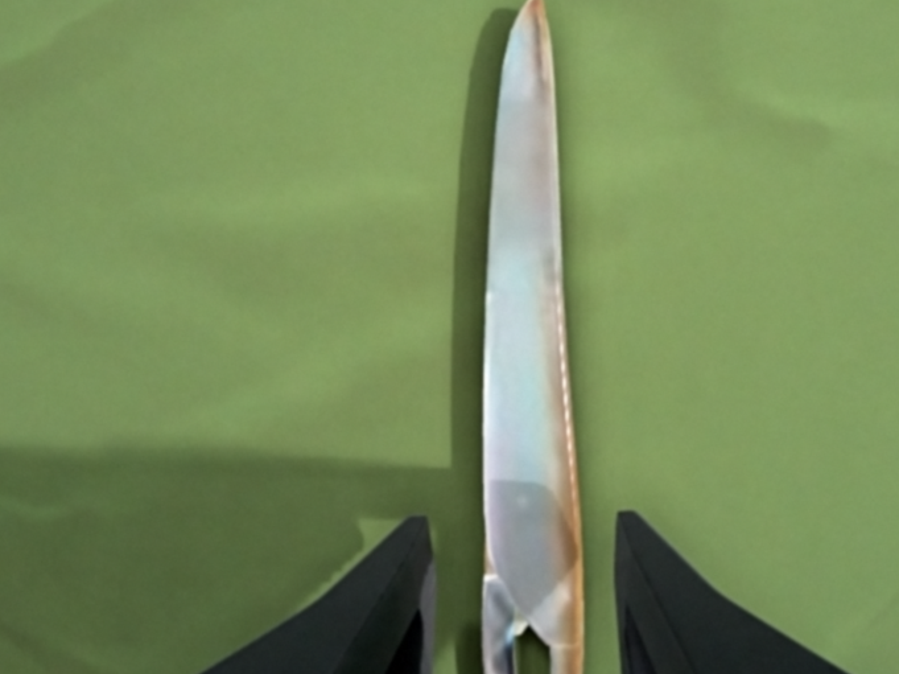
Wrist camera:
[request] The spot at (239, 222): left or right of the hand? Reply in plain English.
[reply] Left, as far as I can tell.
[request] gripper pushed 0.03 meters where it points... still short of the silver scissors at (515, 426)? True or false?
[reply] False.
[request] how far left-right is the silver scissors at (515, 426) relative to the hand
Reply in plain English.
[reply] Looks like 0.001 meters left.
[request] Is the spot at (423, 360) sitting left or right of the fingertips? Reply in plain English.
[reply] Looks like left.
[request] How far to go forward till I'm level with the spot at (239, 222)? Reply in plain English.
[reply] 0.037 meters from the fingertips.
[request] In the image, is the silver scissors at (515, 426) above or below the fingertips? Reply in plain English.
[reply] In the image, the silver scissors at (515, 426) is above the fingertips.
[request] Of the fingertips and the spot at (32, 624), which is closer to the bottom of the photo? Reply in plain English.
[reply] The spot at (32, 624) is closer to the bottom edge than the fingertips.
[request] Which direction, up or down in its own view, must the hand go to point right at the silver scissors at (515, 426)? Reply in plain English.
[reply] In the picture, up.
